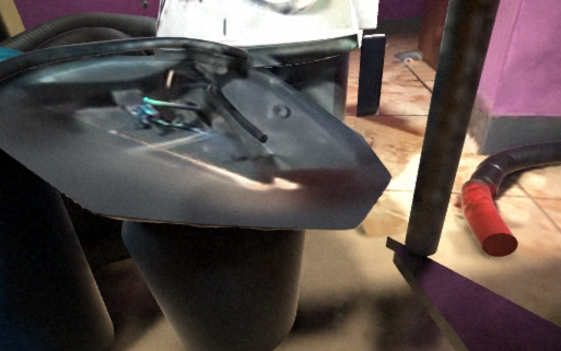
farther from camera: the spot at (290,88) or the dark grey panel near (156,129)? Reply in plain English.
Answer:
Probably the spot at (290,88).
Estimate depth: the spot at (135,58). Give it in mm. Reply in plain English.
Answer:
I'd estimate 269 millimeters.
the depth at the spot at (209,297) in mm? Reply in plain English.
Answer:
Looks like 238 millimeters.
What's the depth to the spot at (454,66) in mm? Reply in plain English.
Answer:
That's 152 millimeters.
please estimate depth for the spot at (306,295)
Give it in mm. Reply in plain English.
Answer:
About 372 millimeters from the camera.
